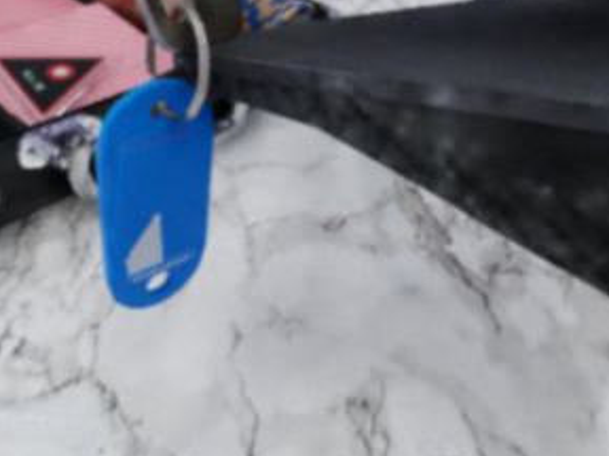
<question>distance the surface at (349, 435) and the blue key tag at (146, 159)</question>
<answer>approx. 12.3 cm</answer>
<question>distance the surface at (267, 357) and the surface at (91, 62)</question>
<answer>approx. 17.6 cm</answer>
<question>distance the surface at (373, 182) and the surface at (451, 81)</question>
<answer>approx. 21.8 cm</answer>
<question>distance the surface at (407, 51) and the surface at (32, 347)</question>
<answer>approx. 16.7 cm</answer>
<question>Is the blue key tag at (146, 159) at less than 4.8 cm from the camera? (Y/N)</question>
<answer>N</answer>
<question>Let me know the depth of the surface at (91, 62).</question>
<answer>approx. 27.8 cm</answer>
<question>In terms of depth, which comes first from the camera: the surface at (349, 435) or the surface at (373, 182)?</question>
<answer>the surface at (349, 435)</answer>
